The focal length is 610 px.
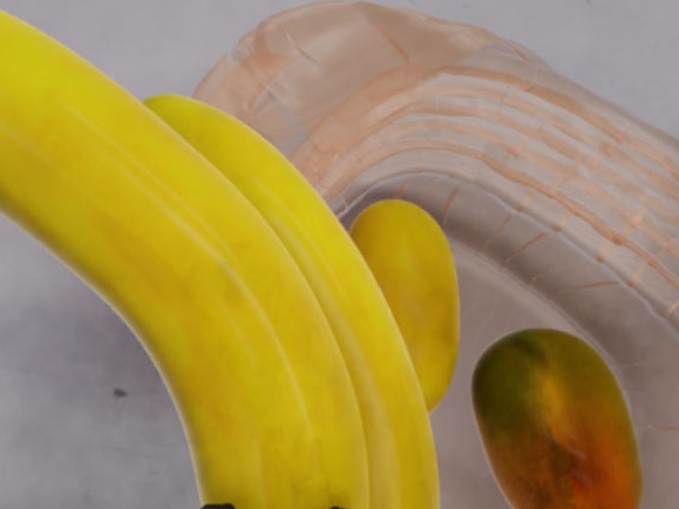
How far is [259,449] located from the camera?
112 millimetres

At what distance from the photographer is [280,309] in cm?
11.8

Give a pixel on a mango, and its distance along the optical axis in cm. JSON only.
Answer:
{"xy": [536, 433], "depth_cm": 29.1}

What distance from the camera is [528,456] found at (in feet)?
0.960

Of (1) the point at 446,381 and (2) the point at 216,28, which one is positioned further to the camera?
(2) the point at 216,28

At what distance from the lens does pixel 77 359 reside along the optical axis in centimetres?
32.6

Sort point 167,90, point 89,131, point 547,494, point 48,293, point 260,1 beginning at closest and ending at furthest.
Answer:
point 89,131
point 547,494
point 48,293
point 167,90
point 260,1

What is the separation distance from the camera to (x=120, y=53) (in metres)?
0.386

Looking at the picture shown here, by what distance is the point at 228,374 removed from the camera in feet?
0.373

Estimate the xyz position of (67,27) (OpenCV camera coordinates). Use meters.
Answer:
(-0.175, -0.146, 0.385)

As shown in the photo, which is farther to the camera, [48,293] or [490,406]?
[48,293]

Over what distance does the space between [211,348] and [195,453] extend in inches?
0.89

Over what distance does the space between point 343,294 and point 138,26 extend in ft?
1.043

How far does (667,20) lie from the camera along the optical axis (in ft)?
1.509

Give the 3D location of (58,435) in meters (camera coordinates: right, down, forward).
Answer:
(-0.150, 0.097, 0.312)

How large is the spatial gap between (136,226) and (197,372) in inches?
1.18

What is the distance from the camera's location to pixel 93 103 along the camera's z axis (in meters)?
0.115

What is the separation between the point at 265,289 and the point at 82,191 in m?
0.039
